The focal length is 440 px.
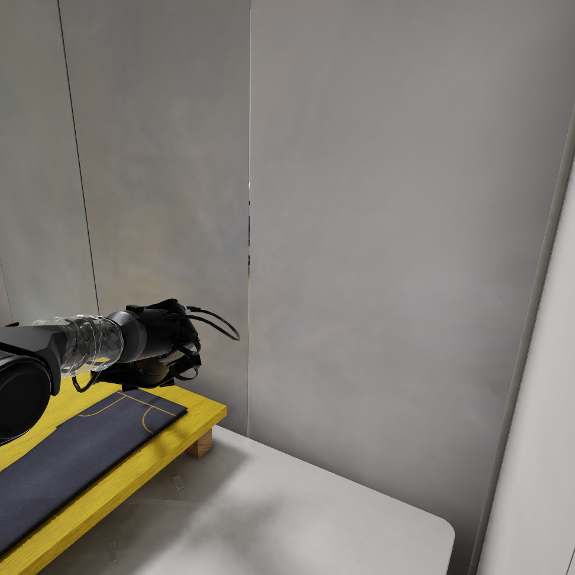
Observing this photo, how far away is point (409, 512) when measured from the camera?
27.64 inches

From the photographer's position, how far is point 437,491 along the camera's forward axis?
0.738 metres

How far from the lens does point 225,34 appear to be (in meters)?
0.673

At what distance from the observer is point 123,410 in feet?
2.537

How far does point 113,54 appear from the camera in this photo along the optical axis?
774 millimetres

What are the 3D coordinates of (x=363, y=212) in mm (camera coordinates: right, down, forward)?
(112, -111, 654)

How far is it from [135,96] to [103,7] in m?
0.151

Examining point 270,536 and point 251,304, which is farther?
point 251,304

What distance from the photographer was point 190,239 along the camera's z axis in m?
0.819

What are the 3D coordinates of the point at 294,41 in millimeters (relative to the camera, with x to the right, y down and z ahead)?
(11, -349, 629)

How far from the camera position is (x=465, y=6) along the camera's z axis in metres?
0.529

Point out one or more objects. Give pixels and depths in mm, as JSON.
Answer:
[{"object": "trousers", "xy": [47, 490], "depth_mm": 601}, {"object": "yellow wooden platform", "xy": [86, 515], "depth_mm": 574}]

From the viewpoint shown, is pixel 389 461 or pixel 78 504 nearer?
pixel 78 504

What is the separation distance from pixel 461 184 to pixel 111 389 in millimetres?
711

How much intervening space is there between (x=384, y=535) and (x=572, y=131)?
598 mm

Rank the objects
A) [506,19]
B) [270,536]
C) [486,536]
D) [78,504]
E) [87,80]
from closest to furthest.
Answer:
1. [506,19]
2. [78,504]
3. [270,536]
4. [486,536]
5. [87,80]

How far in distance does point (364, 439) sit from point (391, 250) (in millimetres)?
339

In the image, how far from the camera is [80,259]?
38.52 inches
